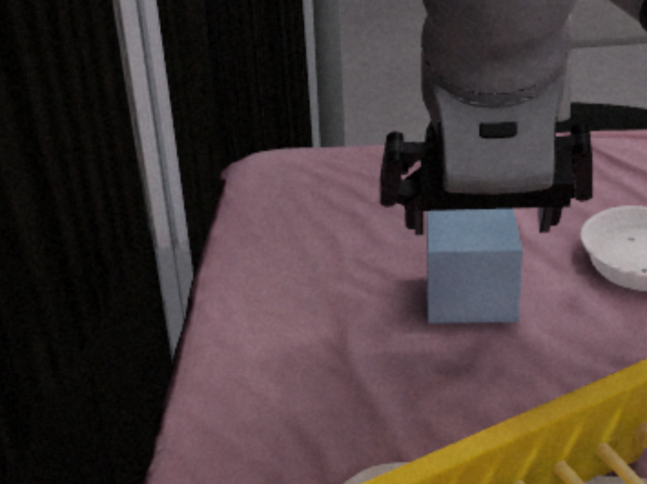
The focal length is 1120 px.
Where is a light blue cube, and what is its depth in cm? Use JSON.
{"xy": [487, 257], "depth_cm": 86.4}
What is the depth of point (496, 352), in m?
0.868
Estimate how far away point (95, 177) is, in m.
1.354
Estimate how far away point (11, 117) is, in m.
1.223
